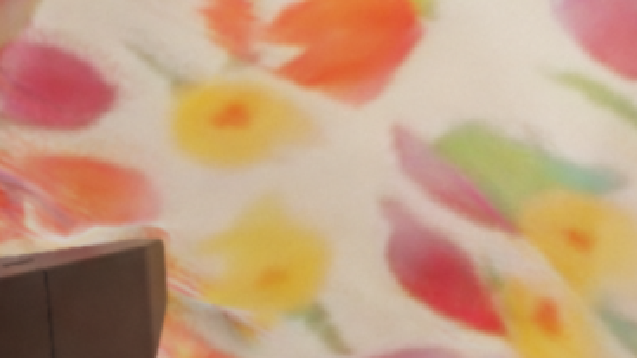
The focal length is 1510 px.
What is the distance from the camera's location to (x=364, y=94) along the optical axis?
9.87 inches

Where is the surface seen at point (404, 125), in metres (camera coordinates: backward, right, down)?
(-0.258, 0.015, -0.009)

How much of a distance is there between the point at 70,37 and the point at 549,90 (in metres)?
0.08

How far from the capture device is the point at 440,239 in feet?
0.91

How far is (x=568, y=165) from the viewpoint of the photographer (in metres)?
0.25

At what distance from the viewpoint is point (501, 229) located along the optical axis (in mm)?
269

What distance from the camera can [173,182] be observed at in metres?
0.25

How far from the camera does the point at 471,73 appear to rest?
0.25 m

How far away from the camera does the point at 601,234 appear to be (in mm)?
260

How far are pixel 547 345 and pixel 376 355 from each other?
3.5 cm

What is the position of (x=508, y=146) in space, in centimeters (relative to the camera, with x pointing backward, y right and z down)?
(-25.5, 3.2, -0.6)

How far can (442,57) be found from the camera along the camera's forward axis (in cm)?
24.6

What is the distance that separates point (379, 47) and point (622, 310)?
0.225 feet

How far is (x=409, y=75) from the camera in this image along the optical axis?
24.9 centimetres

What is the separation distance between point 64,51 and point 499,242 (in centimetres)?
8.8

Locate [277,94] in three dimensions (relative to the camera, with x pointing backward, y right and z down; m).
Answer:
(-0.244, -0.007, -0.014)
